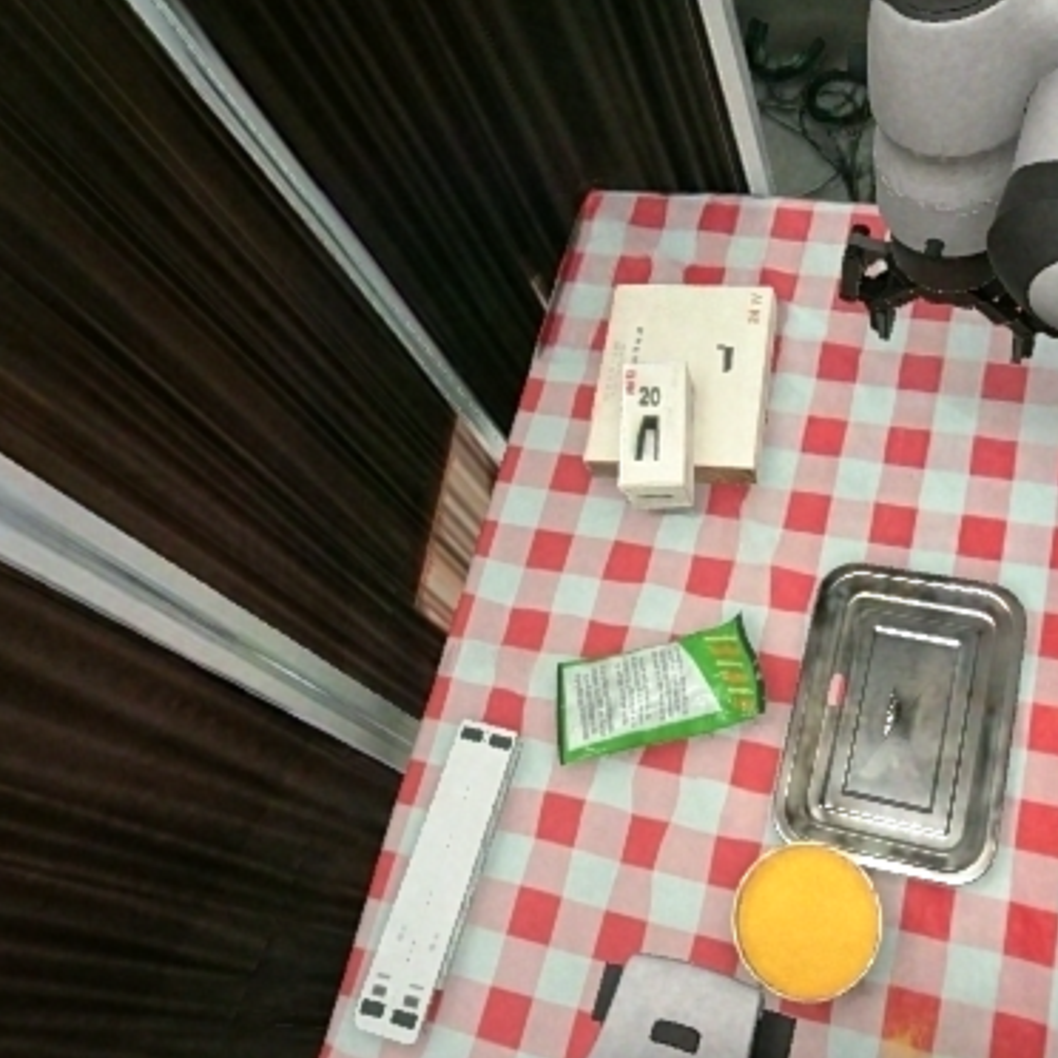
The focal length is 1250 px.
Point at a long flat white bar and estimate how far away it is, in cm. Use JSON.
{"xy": [396, 1013], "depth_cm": 101.2}
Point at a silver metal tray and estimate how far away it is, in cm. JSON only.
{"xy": [942, 749], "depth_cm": 103.9}
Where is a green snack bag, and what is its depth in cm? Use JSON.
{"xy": [701, 684], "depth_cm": 106.4}
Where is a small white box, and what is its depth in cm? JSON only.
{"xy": [655, 487], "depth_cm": 110.7}
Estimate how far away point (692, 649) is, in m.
1.081
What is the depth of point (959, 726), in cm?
104.5
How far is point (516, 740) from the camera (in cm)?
110.3
